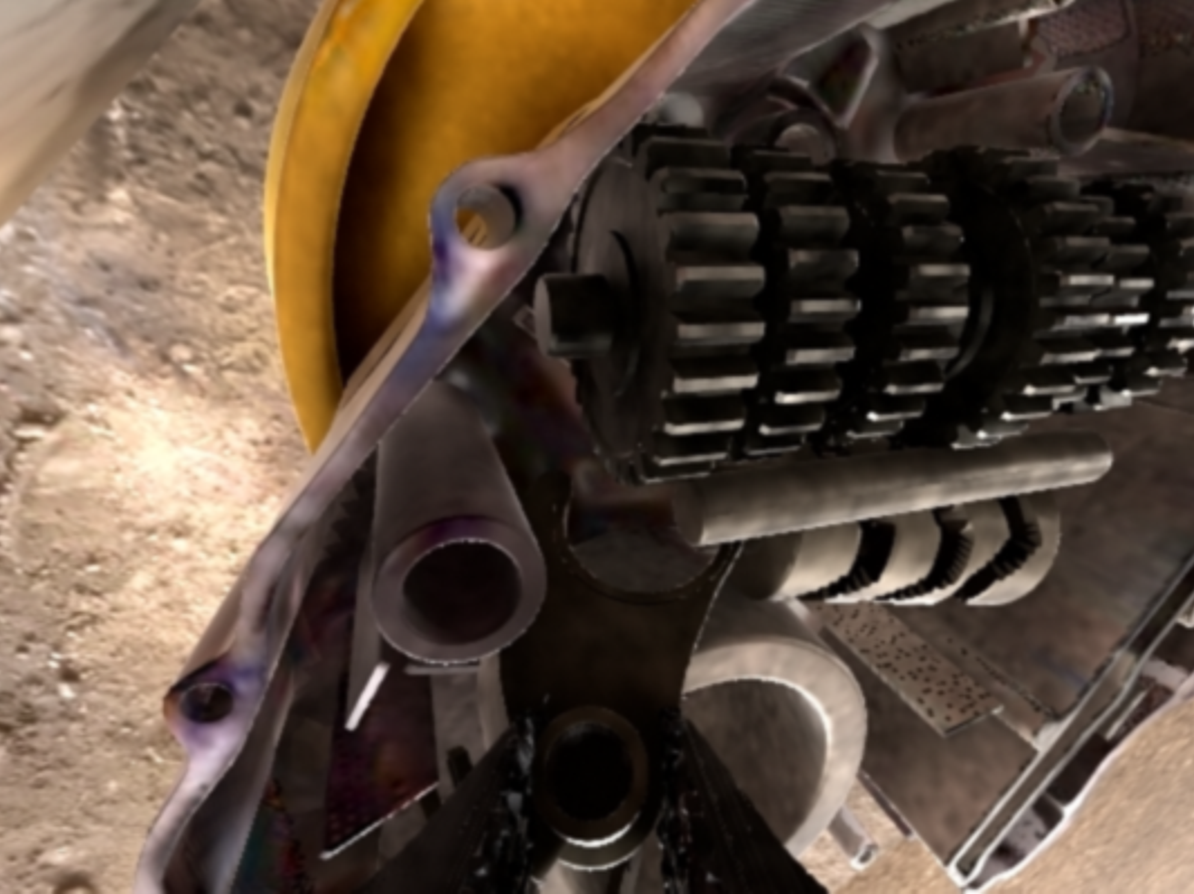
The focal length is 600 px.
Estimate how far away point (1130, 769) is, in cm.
84.2
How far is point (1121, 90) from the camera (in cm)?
11.9
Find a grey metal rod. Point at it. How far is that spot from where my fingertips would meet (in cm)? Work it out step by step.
Where the fingertips would meet: at (604, 745), depth ≈ 9.3 cm
Grey metal rod: at (877, 485), depth ≈ 9.8 cm
Ahead = object depth − fingertip depth = 9.8 − 9.3 = 0.5 cm
Right of the fingertips ≈ 4.4 cm
Down from the fingertips ≈ -4.0 cm
Distance = √(ahead² + right² + down²) = √(0.5² + 4.4² + (-4.0)²) = 6.0 cm
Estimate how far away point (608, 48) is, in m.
0.148
